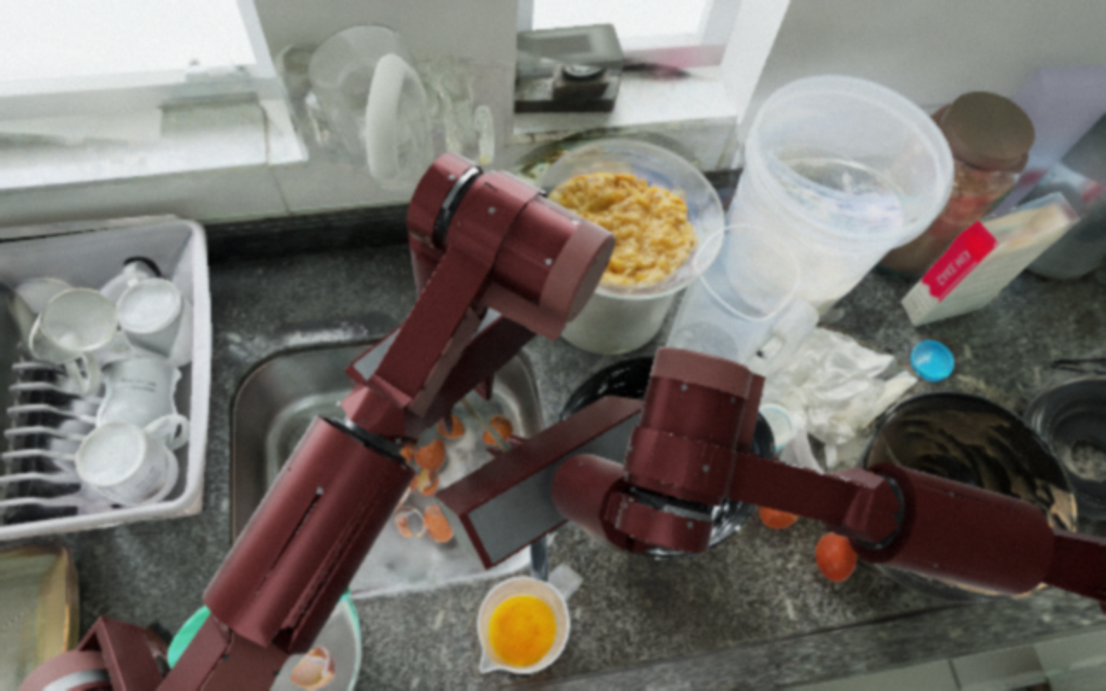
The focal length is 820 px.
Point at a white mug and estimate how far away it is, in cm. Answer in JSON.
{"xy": [118, 460], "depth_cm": 89.0}
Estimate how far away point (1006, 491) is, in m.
0.961
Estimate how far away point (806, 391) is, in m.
1.050
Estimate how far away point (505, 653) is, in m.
0.890
